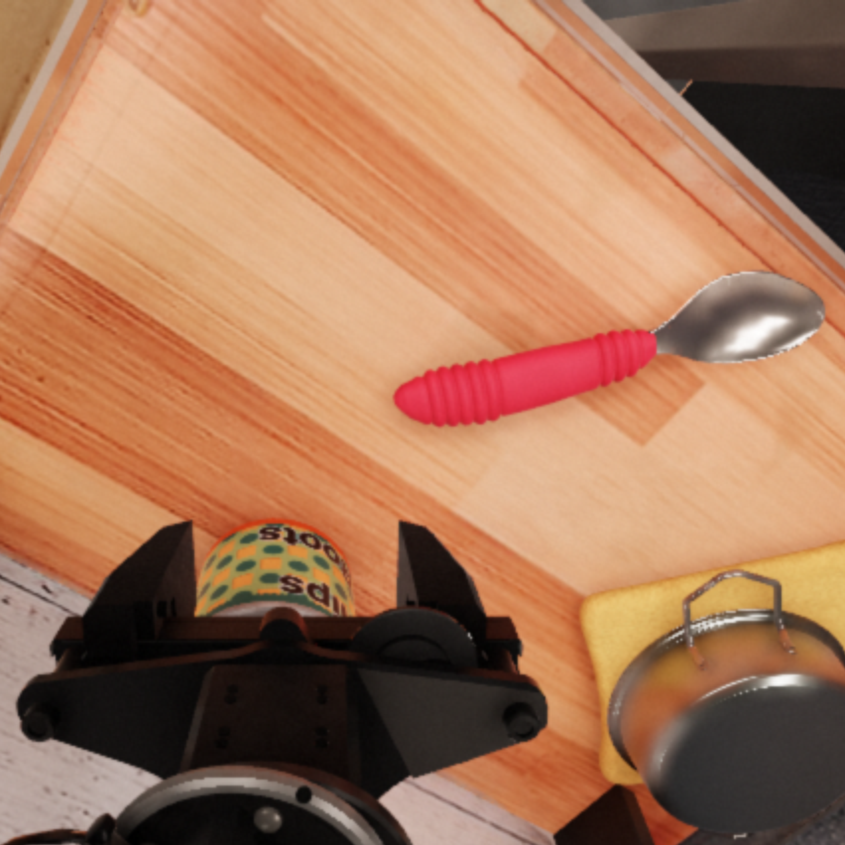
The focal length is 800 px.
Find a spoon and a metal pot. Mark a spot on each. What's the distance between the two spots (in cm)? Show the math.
Spoon: at (736, 298), depth ≈ 26.9 cm
Metal pot: at (701, 734), depth ≈ 30.5 cm
Offset across the image ≈ 15.9 cm
Depth offset = 30.5 - 26.9 = 3.6 cm
Total distance = √(offset across the image² + depth offset²) = √(15.9² + 3.6²) = 16.3 cm
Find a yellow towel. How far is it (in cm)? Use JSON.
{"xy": [808, 590], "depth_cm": 31.5}
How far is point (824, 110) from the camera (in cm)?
66.0
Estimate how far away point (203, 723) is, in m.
0.13
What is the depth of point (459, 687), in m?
0.15
